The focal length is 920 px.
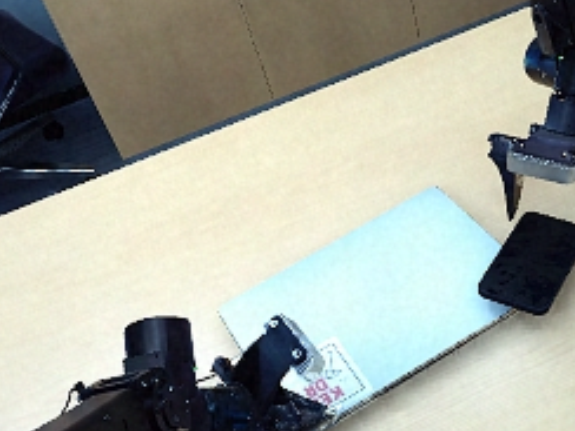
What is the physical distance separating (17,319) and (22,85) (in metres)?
1.276

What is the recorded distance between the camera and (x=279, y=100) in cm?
277.1

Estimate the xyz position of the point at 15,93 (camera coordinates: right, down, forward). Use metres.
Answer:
(-0.703, -0.318, 2.375)

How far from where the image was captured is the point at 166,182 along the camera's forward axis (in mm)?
1373

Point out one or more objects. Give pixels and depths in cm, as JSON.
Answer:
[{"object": "black rounded slab", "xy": [512, 283], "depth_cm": 100.7}]

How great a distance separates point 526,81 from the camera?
51.87 inches

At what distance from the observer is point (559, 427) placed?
913mm

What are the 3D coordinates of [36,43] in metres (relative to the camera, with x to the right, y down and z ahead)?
(-0.680, -0.468, 2.485)

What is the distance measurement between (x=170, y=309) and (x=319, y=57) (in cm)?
166.1

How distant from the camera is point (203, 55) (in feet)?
8.549

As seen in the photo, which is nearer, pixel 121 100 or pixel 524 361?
pixel 524 361

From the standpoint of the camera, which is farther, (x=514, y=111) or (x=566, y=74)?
(x=514, y=111)

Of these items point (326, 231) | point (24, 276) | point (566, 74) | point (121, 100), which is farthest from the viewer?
point (121, 100)

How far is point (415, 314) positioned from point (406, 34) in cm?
184.2

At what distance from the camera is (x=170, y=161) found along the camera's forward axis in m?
1.409

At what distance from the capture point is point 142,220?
52.13 inches

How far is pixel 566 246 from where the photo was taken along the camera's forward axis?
1051 millimetres

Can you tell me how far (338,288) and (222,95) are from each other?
5.533ft
